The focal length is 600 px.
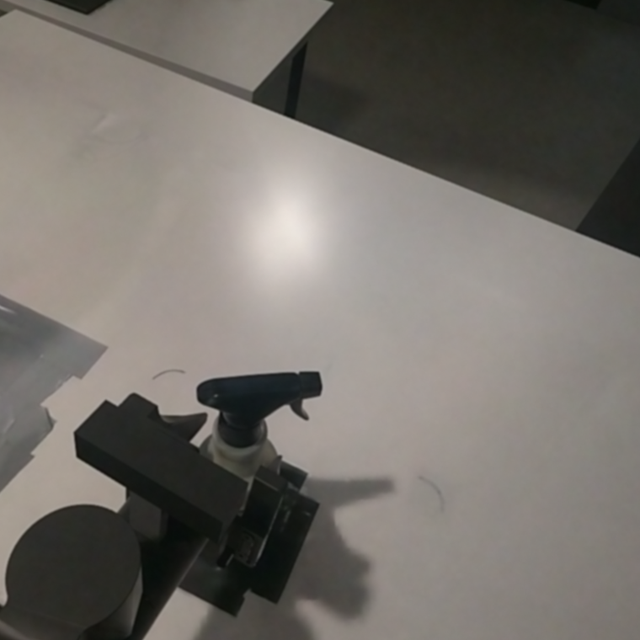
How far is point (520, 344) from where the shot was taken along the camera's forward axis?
31.05 inches

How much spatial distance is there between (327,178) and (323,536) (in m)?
0.545

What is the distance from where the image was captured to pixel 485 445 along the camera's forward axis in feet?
2.252

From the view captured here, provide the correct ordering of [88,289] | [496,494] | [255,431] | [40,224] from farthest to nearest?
1. [40,224]
2. [88,289]
3. [496,494]
4. [255,431]

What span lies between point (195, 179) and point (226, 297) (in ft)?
0.742

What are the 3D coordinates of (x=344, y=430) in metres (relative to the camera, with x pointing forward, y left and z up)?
(0.665, -0.026, -0.122)

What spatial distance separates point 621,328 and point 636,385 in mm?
92

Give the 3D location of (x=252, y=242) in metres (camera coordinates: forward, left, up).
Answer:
(0.814, 0.093, 0.105)

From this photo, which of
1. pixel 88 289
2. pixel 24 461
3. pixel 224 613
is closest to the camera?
pixel 224 613

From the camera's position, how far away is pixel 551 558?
620mm

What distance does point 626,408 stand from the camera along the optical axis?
0.756m

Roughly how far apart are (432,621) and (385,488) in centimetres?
12.8

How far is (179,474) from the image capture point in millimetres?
302

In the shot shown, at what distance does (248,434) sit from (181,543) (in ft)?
0.284

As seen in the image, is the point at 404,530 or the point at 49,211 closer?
the point at 404,530

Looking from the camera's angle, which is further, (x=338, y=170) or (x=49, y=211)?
(x=338, y=170)

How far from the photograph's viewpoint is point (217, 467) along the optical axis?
30.9 centimetres

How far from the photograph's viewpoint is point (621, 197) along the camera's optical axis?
1.444 metres

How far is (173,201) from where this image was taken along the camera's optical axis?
0.836 m

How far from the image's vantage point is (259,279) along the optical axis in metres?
0.777

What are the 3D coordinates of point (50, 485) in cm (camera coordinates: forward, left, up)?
(57.1, 25.9, -15.9)

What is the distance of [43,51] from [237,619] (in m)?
0.951

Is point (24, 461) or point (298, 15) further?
point (298, 15)
